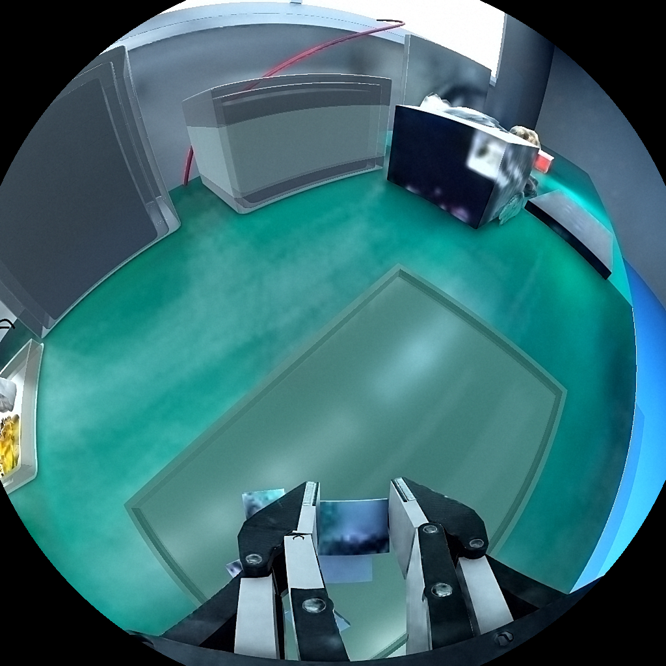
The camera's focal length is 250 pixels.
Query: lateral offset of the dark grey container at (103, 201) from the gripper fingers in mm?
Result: 292 to the left
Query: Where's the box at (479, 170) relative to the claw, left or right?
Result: right
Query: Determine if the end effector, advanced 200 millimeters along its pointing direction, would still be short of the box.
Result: no
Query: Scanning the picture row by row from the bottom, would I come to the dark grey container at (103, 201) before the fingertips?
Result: no
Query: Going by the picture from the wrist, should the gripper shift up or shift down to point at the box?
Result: up
